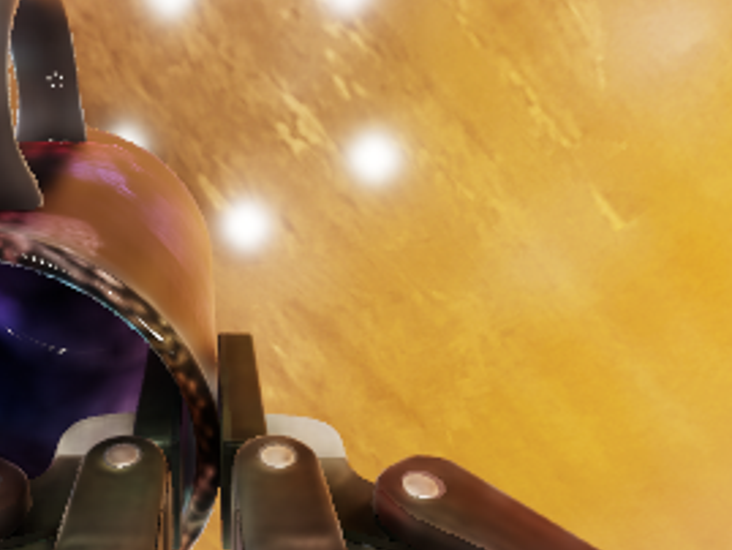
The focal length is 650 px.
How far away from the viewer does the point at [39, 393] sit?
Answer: 17.5 cm
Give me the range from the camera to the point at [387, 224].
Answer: 21.9 cm
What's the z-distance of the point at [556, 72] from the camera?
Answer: 21.3 cm
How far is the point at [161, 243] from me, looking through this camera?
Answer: 12.4 cm
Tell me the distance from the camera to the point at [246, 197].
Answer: 20.5 cm
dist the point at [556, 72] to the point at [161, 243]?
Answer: 13.9 cm
